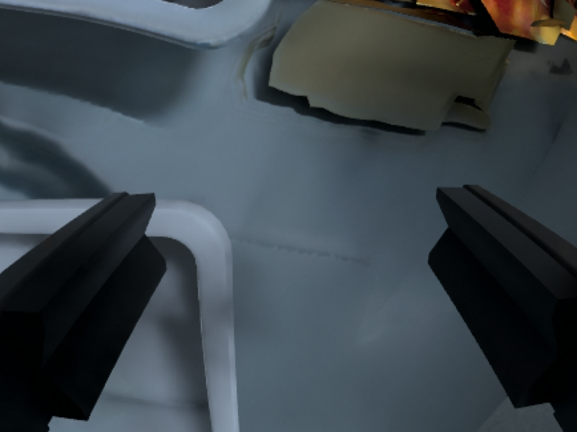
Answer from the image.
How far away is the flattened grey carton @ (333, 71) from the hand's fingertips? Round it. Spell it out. Six inches
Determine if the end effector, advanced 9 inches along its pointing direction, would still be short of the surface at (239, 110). No
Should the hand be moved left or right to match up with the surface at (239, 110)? Left
